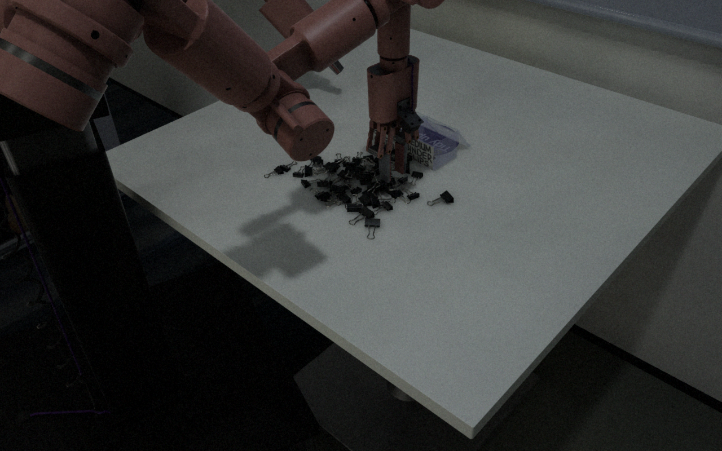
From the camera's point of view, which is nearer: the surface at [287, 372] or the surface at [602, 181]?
The closer one is the surface at [602, 181].

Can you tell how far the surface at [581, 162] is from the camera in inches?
Around 46.5 inches.

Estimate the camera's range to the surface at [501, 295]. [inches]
Around 36.1 inches.

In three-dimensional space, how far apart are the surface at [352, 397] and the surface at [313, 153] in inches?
Just about 41.0 inches.

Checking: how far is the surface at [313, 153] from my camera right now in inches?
Close to 30.7 inches.

